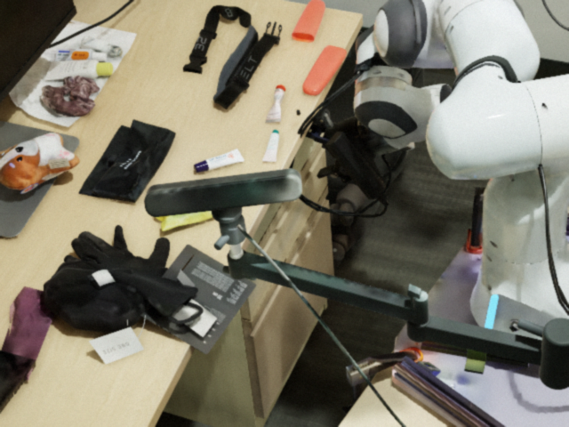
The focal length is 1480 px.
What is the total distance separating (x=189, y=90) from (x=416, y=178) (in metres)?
1.022

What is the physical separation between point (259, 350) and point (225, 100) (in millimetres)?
526

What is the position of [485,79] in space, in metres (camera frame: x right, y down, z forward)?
(0.249, -0.166, 1.832)

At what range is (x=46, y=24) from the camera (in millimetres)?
2449

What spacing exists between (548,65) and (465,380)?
1.740m

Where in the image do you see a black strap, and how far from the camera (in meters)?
(238, 75), 2.591 meters

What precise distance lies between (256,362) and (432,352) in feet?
2.610

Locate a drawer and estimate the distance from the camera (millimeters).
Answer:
(284, 342), 2946 millimeters

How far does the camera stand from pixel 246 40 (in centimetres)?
267.1

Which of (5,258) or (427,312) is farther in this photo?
(5,258)

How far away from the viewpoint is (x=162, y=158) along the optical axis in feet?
8.144

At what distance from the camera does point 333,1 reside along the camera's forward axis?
3734 millimetres

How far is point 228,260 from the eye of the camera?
1.713 metres

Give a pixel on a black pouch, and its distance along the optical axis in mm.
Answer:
(122, 178), 2437 mm

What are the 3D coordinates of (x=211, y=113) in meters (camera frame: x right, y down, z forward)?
(-0.127, -0.173, 2.567)

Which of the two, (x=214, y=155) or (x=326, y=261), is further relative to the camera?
(x=326, y=261)

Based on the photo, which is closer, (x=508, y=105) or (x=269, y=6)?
(x=508, y=105)

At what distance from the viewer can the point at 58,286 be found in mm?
2219

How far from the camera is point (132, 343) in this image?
2200 millimetres

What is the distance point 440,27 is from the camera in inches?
78.43
